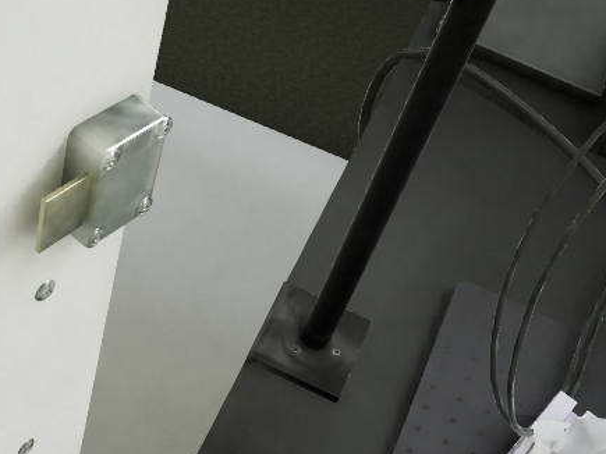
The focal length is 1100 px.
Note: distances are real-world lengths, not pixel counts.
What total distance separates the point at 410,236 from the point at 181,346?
124.8cm

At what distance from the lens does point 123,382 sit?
2.180m

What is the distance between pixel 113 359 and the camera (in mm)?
2211

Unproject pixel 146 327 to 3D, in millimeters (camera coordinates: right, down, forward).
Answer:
(-328, 211, 2292)

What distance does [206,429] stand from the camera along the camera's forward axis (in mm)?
2156

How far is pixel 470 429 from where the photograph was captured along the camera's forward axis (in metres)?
0.949

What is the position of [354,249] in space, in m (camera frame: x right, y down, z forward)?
(0.040, 0.019, 0.880)

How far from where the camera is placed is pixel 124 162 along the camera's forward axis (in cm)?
33.4

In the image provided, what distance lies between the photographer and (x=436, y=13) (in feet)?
4.546

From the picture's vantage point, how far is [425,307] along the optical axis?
1.051 meters

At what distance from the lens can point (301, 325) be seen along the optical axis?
98.4 cm

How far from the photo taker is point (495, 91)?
1.285 meters

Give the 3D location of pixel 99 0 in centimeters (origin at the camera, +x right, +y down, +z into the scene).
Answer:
(-5.5, -6.1, 29.9)

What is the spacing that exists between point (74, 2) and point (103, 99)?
45 millimetres
